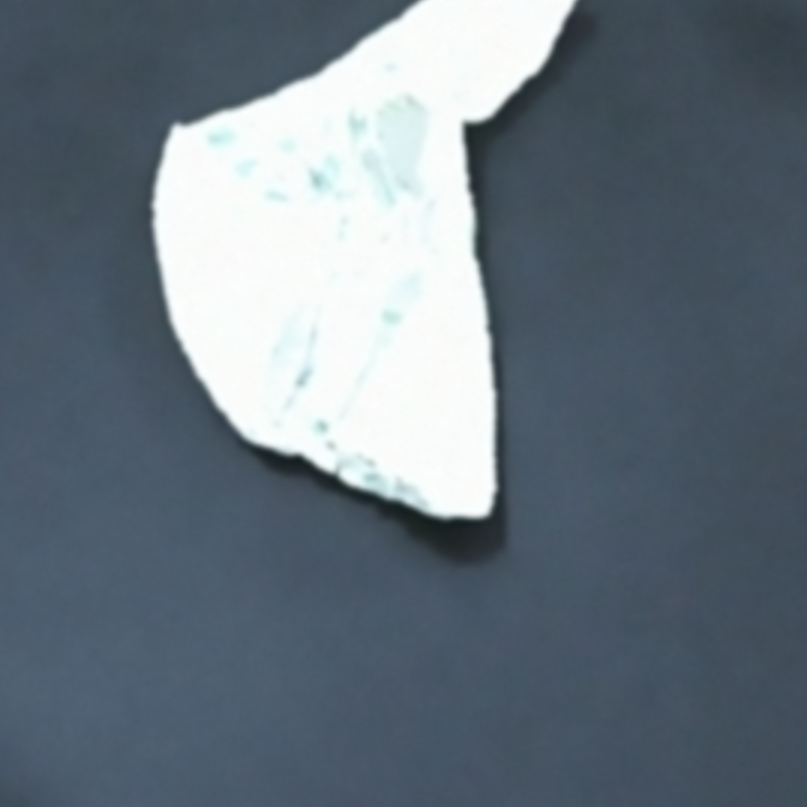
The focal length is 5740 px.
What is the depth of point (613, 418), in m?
2.290
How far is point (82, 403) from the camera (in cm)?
228.9
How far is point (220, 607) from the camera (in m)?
2.190
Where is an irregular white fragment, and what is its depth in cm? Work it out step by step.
Pixel: (283, 220)
Opposite edges: (156, 187), (473, 241)
Span in pixels = √((473 − 156)² + (241 − 187)²) = 322 px
True span ≈ 13.7 cm
Depth = focal length × true span ÷ span in pixels = 5740 × 13.7 ÷ 322 = 244.2 cm
